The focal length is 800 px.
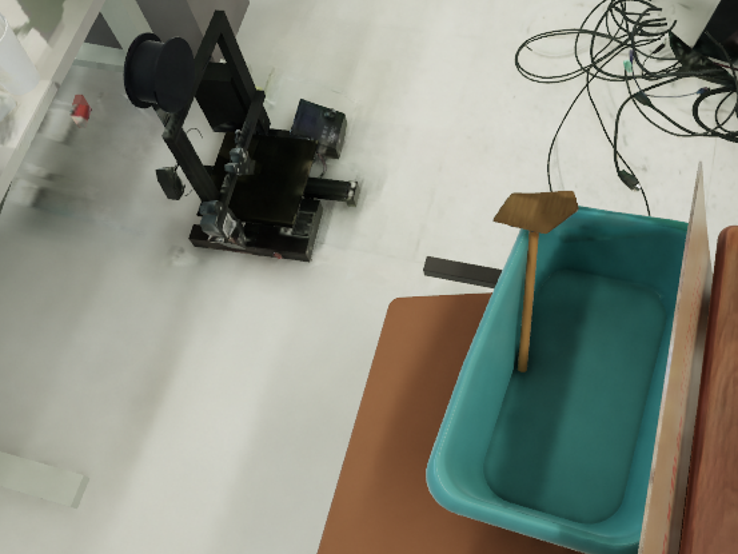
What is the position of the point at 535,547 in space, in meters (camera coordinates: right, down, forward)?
(0.198, 0.321, 0.944)

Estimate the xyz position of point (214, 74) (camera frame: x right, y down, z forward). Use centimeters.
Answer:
(-34.9, -45.8, 180.4)

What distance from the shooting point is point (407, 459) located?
1011 mm

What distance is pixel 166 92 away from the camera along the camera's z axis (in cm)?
136.1

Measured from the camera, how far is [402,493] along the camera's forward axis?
0.995m

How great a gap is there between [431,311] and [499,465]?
0.749ft

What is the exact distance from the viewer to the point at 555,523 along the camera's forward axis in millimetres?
791

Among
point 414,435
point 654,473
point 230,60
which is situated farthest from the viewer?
point 230,60

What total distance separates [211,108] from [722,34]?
1.206 metres

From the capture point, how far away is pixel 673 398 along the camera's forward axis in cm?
76.5

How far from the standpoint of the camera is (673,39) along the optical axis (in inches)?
76.65

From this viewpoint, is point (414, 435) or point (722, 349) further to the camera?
point (414, 435)

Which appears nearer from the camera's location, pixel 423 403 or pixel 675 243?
pixel 675 243

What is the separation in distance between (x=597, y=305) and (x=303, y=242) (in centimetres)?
89.3

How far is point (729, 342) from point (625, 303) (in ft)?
0.633

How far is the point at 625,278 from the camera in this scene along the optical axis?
106.1 centimetres

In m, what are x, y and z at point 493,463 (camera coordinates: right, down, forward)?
(0.153, 0.230, 0.983)

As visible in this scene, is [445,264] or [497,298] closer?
[497,298]

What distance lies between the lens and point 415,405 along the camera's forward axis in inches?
40.96

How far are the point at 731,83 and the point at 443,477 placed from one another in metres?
1.455

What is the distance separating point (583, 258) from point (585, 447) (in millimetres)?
250

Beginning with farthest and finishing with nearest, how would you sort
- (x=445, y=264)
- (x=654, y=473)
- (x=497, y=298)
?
(x=445, y=264) > (x=497, y=298) > (x=654, y=473)

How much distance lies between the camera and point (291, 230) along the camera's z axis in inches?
72.39
